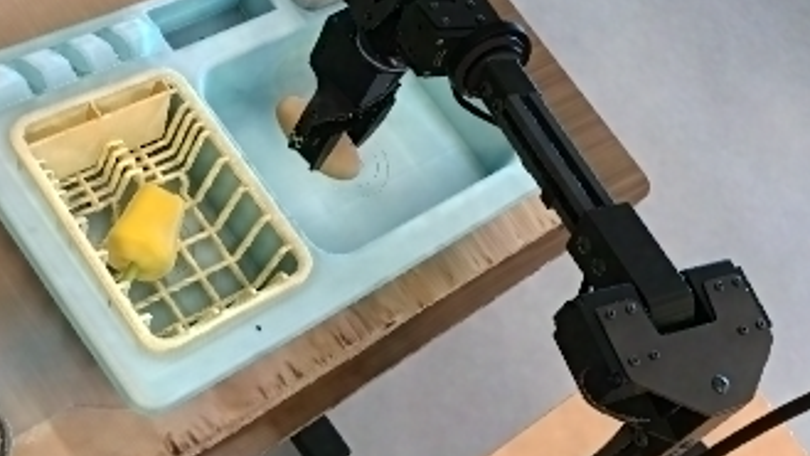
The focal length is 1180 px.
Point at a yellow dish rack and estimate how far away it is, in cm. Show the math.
Pixel: (40, 141)
Edge pixels: (88, 91), (237, 317)
Apparent size = √((237 − 88)² + (317 − 91)²) = 271 px
Real size ≈ 18.3 cm
Depth = focal length × real size / apparent size = 1180 × 18.3 / 271 = 79.7 cm
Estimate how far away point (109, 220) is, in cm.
81.5
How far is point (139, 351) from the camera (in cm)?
72.8
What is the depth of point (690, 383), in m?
0.534
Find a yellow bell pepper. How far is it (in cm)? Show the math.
Pixel: (151, 252)
Edge pixels: (119, 219), (177, 257)
Apparent size = √((177 − 119)² + (257 − 219)²) = 69 px
Real size ≈ 4.4 cm
Depth = focal length × real size / apparent size = 1180 × 4.4 / 69 = 75.2 cm
